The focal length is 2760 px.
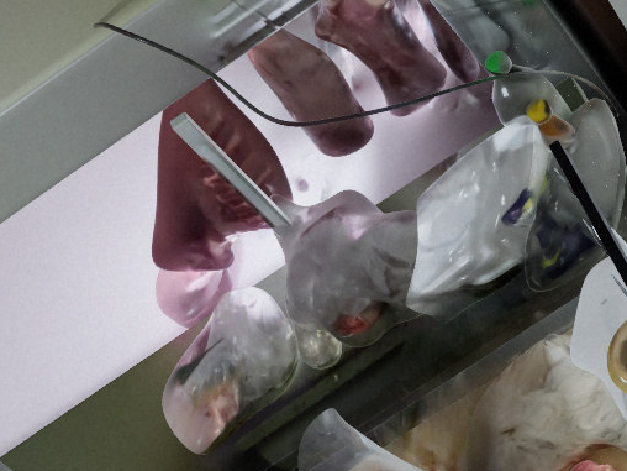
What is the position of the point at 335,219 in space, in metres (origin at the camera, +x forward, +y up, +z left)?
(4.224, 0.025, -0.033)

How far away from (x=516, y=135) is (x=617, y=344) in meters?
0.80

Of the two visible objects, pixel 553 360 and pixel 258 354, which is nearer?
pixel 553 360

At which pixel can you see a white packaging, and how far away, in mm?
(448, 273), 4074 mm

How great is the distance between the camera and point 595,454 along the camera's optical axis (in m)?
3.78

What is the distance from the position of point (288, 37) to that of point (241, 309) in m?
0.43

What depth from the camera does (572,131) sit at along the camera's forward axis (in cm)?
412.8

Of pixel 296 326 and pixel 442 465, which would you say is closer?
pixel 442 465

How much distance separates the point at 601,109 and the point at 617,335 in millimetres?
848

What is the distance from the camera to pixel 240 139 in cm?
435.5

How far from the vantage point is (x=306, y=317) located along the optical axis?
4217 millimetres

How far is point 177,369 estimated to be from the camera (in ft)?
14.19

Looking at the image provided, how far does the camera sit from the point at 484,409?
3879 millimetres

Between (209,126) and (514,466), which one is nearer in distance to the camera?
(514,466)

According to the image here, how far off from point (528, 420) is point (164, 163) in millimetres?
838

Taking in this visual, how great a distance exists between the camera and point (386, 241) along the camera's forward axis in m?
4.17

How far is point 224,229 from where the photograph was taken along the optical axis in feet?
14.66

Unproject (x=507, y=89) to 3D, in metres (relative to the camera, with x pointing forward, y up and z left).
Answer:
(4.107, 0.217, -0.289)
